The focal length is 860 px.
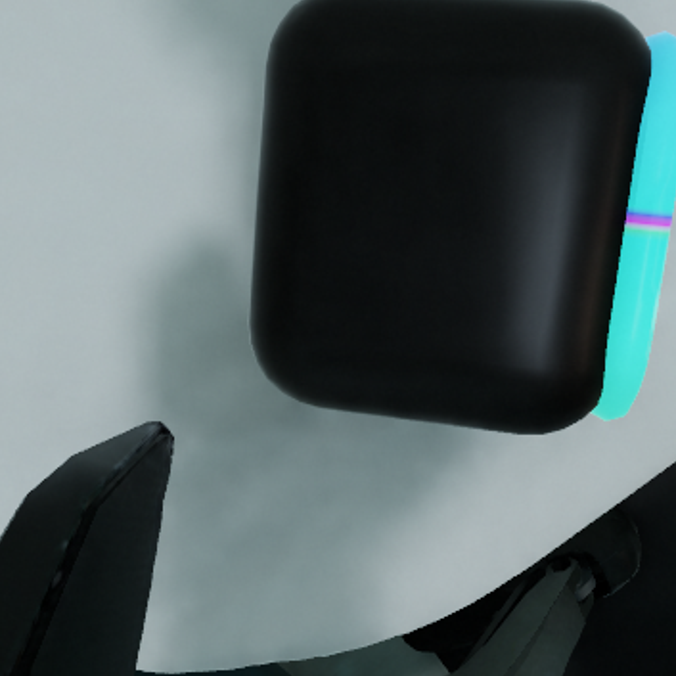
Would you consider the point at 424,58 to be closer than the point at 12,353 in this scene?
Yes

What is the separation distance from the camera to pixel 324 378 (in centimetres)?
15.4

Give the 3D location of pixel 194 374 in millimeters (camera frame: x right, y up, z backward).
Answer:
(-39, -10, -240)

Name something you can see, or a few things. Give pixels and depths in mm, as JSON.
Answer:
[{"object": "small speaker", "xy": [468, 167], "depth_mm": 141}]

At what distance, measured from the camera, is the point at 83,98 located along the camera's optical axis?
236 millimetres

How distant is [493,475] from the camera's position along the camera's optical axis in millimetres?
245

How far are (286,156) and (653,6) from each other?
0.111 m

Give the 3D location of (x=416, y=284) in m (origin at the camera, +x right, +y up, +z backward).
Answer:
(0.013, 0.009, -0.146)

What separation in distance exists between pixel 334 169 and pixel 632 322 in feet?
0.185

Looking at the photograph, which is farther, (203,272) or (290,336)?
(203,272)

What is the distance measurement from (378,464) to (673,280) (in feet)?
0.308

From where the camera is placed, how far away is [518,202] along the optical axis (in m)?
0.141

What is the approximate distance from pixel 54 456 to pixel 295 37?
5.91 inches

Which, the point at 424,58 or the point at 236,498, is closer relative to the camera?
the point at 424,58

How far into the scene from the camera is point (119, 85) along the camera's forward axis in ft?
0.767

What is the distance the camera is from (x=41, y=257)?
9.48 inches

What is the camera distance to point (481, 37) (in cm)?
13.9

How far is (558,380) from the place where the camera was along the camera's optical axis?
0.477 feet
